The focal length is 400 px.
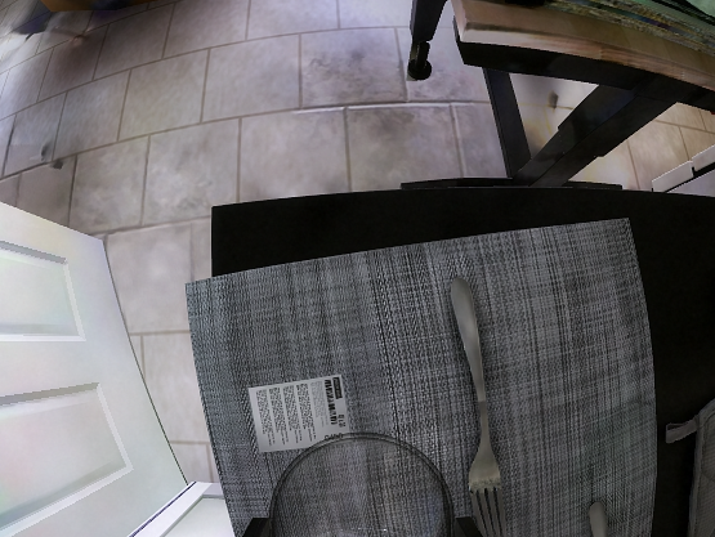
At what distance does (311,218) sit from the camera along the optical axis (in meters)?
0.263

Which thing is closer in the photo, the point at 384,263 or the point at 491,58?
the point at 384,263

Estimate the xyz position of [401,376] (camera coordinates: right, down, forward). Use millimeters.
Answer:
(28, 69, 245)

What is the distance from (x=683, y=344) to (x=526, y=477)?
6.79 inches

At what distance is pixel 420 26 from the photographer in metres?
0.440

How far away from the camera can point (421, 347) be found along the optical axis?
0.248 m

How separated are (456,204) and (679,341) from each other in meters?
0.219

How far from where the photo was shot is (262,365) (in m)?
0.247

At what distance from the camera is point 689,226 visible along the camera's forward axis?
0.259 meters

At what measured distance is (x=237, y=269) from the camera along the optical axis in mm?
258

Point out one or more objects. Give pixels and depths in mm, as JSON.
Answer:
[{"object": "fork", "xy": [490, 478], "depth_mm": 230}]

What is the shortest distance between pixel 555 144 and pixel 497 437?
23.17 inches

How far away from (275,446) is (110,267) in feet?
3.400

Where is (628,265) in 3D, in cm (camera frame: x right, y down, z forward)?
(20.4, -0.5, 25.2)

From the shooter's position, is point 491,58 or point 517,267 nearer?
point 517,267

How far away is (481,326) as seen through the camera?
0.249 m

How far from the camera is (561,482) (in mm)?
231
